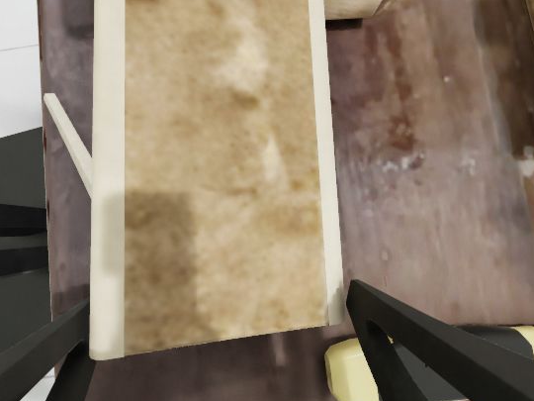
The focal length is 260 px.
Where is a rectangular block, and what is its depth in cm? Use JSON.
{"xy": [206, 222], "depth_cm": 9.5}
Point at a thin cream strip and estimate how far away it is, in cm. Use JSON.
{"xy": [85, 167], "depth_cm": 16.0}
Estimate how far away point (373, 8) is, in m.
0.151
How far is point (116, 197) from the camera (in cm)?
8.8
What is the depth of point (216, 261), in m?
0.095
